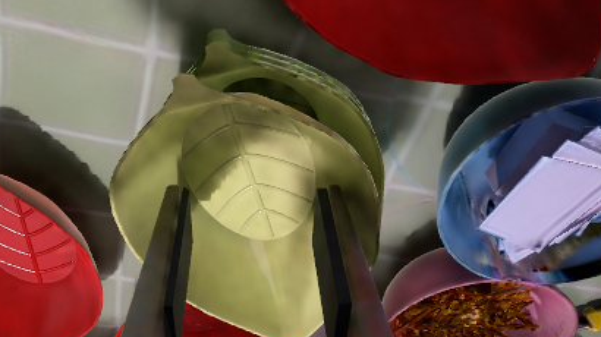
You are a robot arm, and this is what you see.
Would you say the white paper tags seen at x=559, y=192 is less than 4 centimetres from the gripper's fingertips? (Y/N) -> N
